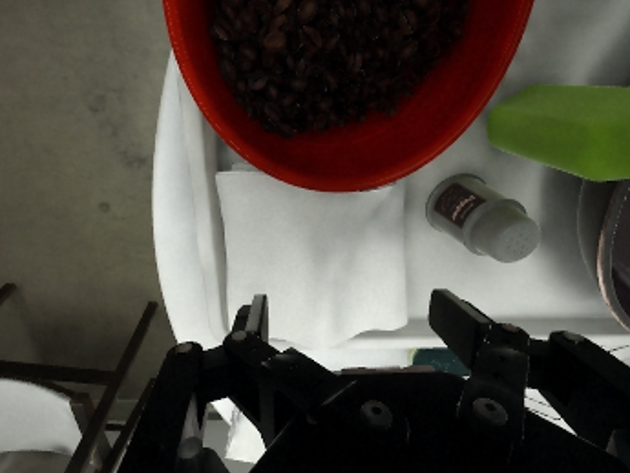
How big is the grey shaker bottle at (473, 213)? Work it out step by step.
Actual span ≈ 7.6 cm
Opposite edges: (434, 188), (532, 251)
Span in pixels = √((532 - 434)² + (251 - 188)²) = 117 px
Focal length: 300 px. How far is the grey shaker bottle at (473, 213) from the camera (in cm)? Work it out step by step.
Depth = focal length × actual span / span in pixels = 300 × 7.6 / 117 = 19.5 cm
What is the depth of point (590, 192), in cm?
20.3
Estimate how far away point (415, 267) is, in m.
0.261
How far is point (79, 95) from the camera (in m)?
0.829
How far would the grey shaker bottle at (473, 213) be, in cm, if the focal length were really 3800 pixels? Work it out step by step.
Depth = focal length × actual span / span in pixels = 3800 × 7.6 / 117 = 246.8 cm
